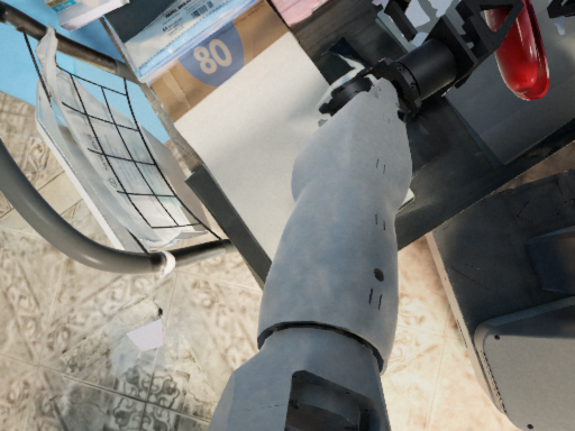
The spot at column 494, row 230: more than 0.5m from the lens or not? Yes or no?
yes

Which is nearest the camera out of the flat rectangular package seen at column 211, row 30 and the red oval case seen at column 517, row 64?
the red oval case

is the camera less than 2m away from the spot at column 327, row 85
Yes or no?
yes

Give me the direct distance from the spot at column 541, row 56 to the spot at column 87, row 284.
roughly 1.495m

